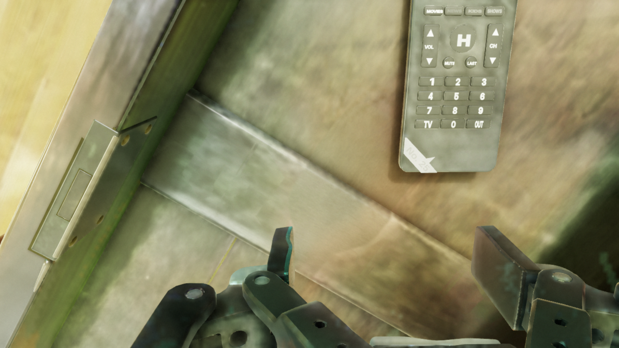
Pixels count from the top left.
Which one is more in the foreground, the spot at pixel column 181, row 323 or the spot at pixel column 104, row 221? The spot at pixel column 181, row 323 is closer to the camera.
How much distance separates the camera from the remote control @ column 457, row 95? Roughly 0.215 m from the viewpoint.
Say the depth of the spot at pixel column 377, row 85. I'd estimate 0.239 m.
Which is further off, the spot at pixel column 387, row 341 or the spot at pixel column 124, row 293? The spot at pixel column 124, row 293 is further.
